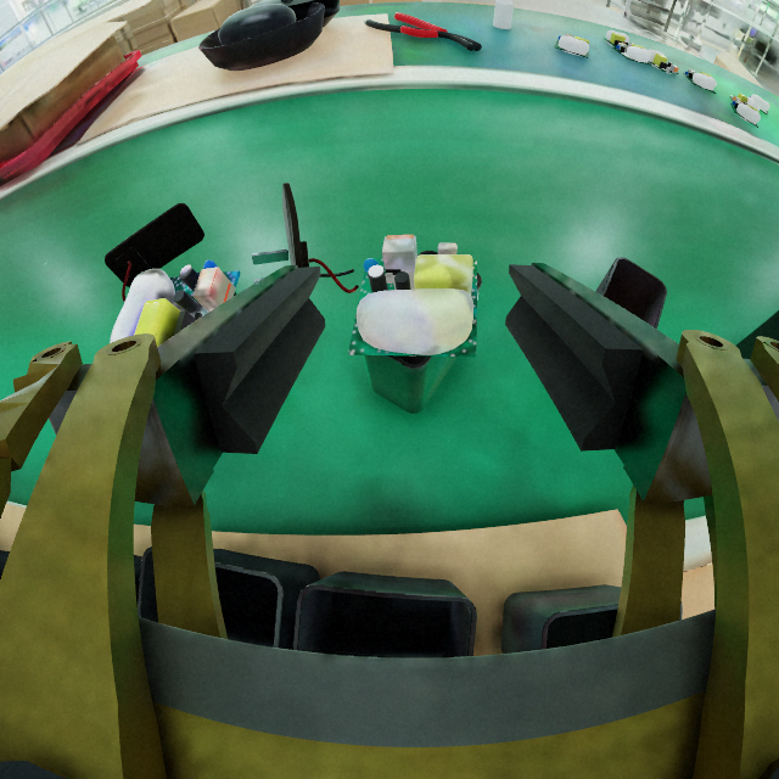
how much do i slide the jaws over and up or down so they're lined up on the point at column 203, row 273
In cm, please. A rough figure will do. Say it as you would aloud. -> Left: eight centimetres and up: zero centimetres
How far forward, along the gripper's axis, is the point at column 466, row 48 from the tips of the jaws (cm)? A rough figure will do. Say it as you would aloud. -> Thirty-six centimetres
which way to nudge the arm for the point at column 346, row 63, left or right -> Left
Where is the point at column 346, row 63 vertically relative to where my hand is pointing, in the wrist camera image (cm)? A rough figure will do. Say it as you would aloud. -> Up: eighteen centimetres
